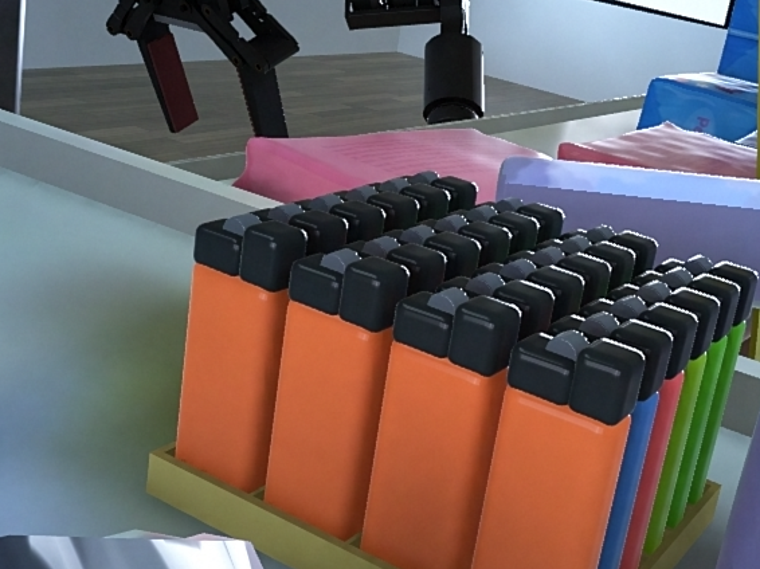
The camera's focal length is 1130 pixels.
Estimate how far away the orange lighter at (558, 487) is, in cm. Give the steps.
True size ≈ 2.1 cm
Edge pixels: (490, 471), (612, 500)
Size in the image = √((612 - 490)² + (500 - 471)²) = 125 px
Depth = focal length × true size / size in the image = 1130 × 2.1 / 125 = 19.0 cm
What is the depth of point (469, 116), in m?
1.29
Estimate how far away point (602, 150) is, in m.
0.52
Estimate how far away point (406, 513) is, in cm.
19.9
